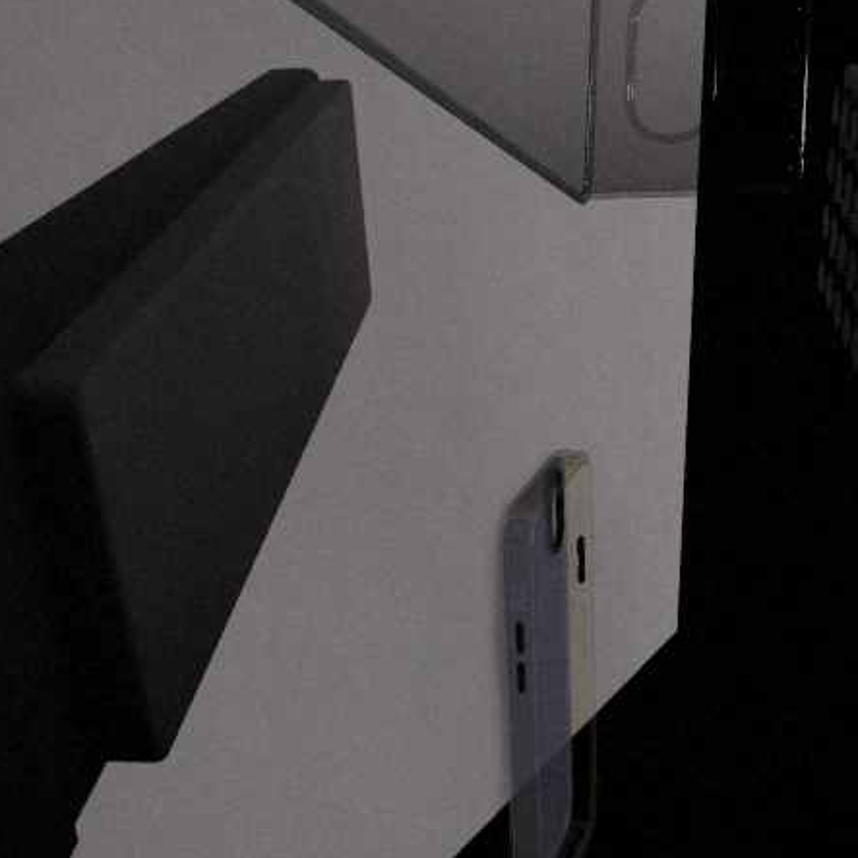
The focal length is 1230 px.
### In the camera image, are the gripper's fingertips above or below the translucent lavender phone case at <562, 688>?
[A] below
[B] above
[B] above

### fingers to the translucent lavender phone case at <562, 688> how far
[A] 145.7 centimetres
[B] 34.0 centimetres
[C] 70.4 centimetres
[B] 34.0 centimetres

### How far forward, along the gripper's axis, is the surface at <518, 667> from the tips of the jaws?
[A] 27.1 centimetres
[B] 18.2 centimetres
[B] 18.2 centimetres

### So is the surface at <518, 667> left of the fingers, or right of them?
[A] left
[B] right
[A] left

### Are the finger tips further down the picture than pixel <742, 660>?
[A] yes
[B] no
[B] no

